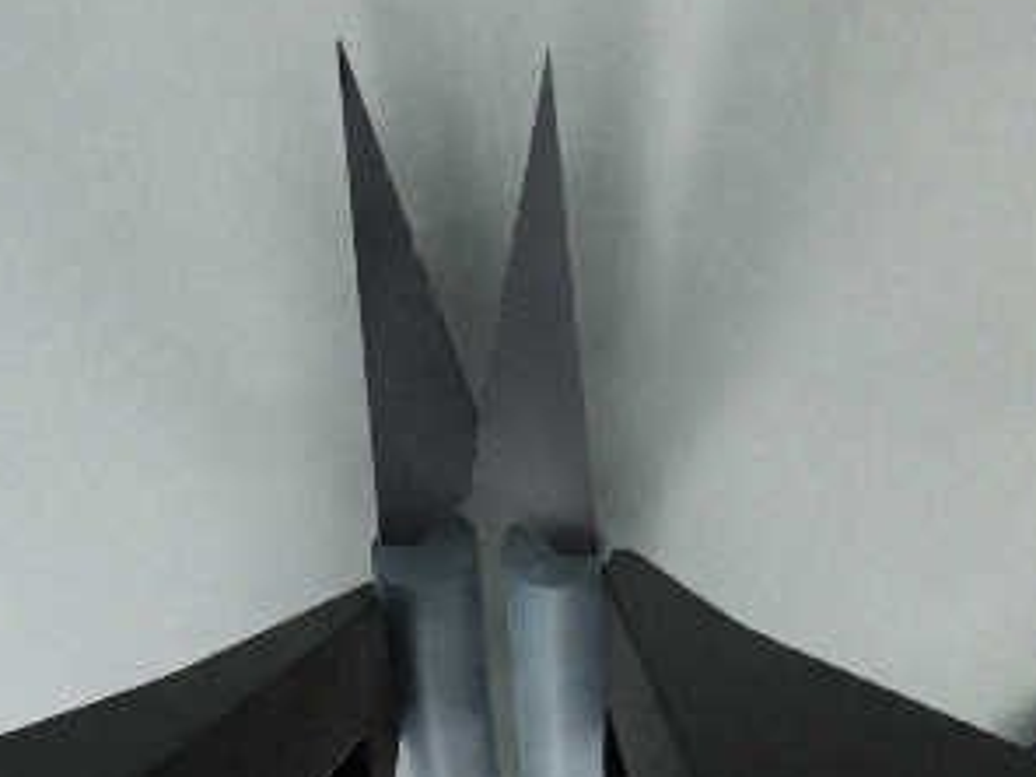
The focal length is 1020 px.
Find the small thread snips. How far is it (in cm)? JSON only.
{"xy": [533, 414], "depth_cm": 7.6}
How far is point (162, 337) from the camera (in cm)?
8.9
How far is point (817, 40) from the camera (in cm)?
7.5
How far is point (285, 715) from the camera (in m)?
0.061
